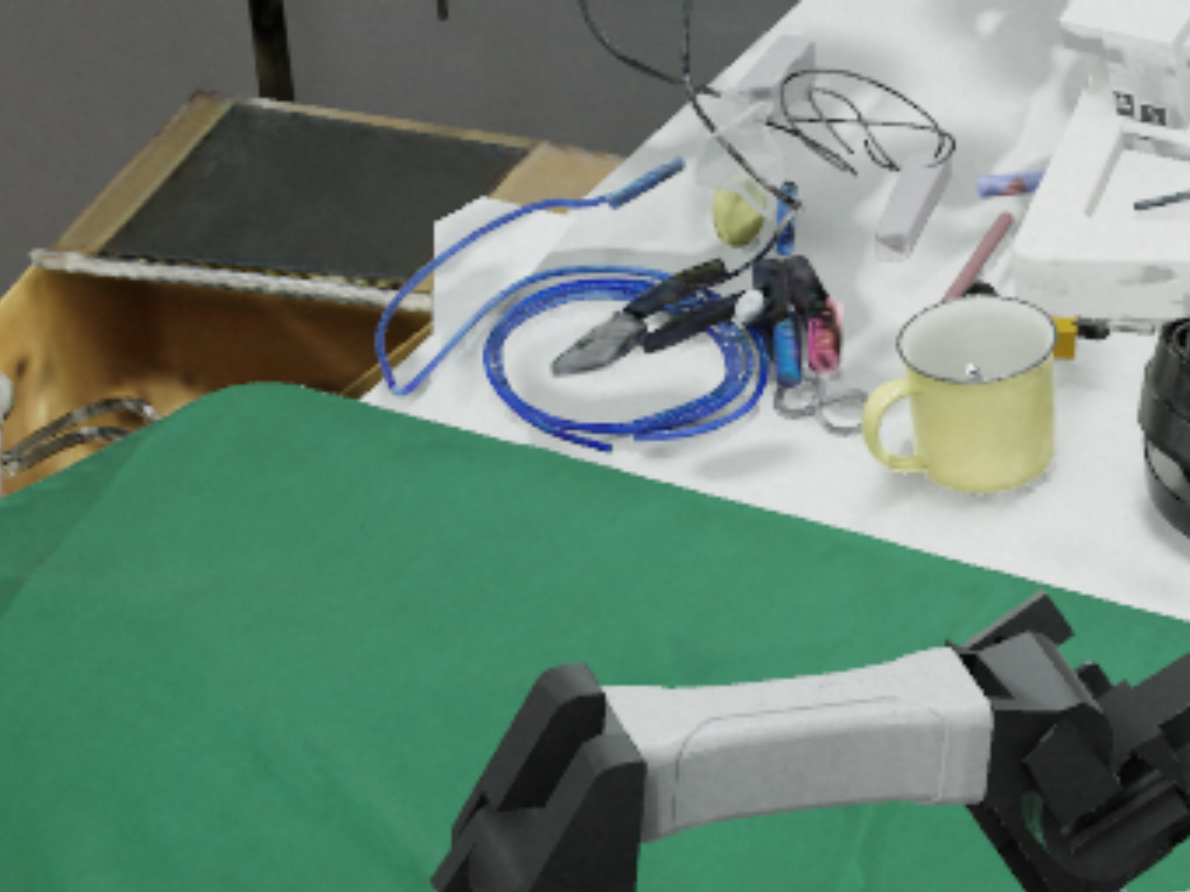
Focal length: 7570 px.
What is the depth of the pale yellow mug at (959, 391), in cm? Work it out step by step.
Actual size ≈ 12.1 cm
Opposite edges: (959, 298), (959, 493)
Apparent size = 493 − 298 = 195 px
Depth = focal length × actual size ÷ apparent size = 7570 × 12.1 ÷ 195 = 469.7 cm
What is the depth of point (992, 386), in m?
4.475
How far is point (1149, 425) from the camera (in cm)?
445.8
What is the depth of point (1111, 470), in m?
4.539
